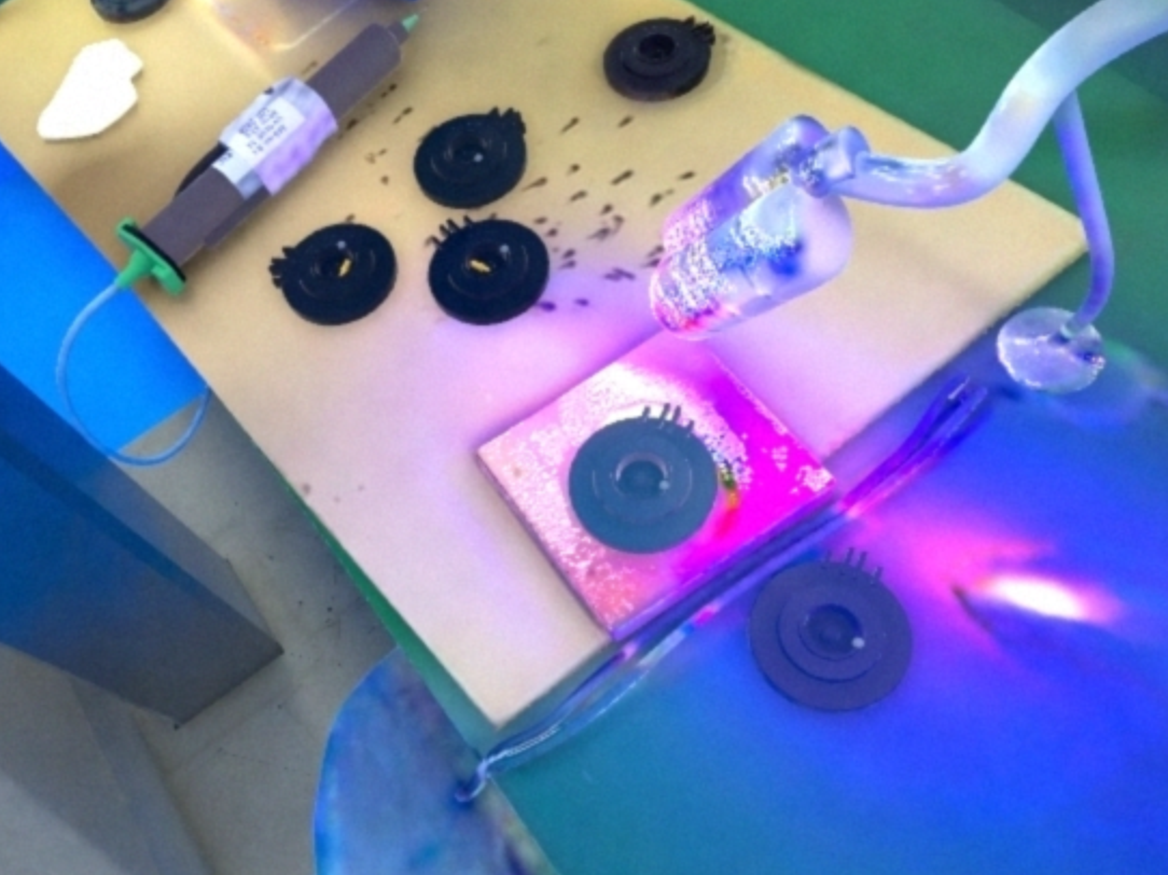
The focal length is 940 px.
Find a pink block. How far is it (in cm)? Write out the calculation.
Location: (662, 367)
Edge pixels: (543, 549), (760, 401)
Apparent size = √((760 - 543)² + (549 - 401)²) = 263 px
True size ≈ 10.0 cm
Distance from the camera = focal length · true size / apparent size = 940 · 10.0 / 263 = 35.7 cm
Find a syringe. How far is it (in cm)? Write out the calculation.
Location: (156, 248)
Edge pixels: (120, 286), (383, 27)
Apparent size = √((383 - 120)² + (286 - 27)²) = 369 px
True size ≈ 18.1 cm
Distance from the camera = focal length · true size / apparent size = 940 · 18.1 / 369 = 46.1 cm
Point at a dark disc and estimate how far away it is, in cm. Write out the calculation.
Location: (636, 498)
Edge pixels: (577, 517), (708, 452)
Apparent size = √((708 - 577)² + (517 - 452)²) = 146 px
True size ≈ 5.4 cm
Distance from the camera = focal length · true size / apparent size = 940 · 5.4 / 146 = 34.8 cm
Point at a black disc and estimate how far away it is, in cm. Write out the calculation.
Location: (641, 74)
Edge pixels: (603, 63), (710, 57)
Apparent size = √((710 - 603)² + (63 - 57)²) = 107 px
True size ≈ 5.0 cm
Distance from the camera = focal length · true size / apparent size = 940 · 5.0 / 107 = 43.9 cm
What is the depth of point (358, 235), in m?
0.434
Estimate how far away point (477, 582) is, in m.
0.360
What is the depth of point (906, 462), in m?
0.351
